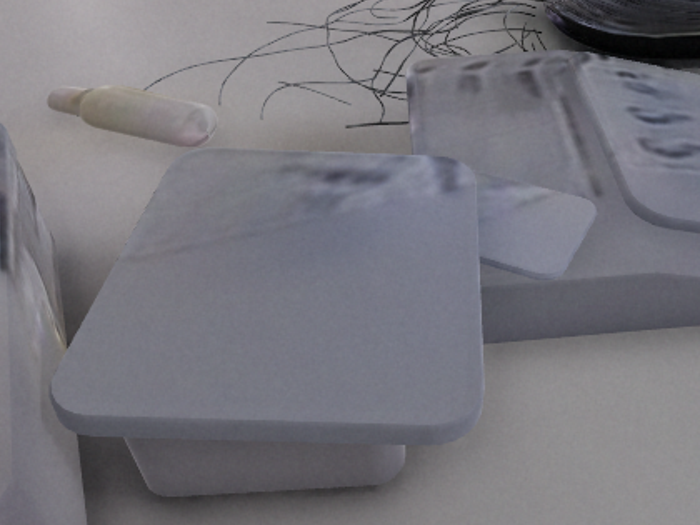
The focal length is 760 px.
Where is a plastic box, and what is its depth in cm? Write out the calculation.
Location: (239, 305)
Opposite edges: (100, 290), (481, 300)
Size in pixels = √((481 - 100)² + (300 - 290)²) = 381 px
Actual size ≈ 6.9 cm
Distance from the camera = focal length × actual size / size in pixels = 760 × 6.9 / 381 = 13.8 cm
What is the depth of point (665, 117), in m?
0.216
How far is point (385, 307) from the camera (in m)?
0.139
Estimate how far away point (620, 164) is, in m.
0.187
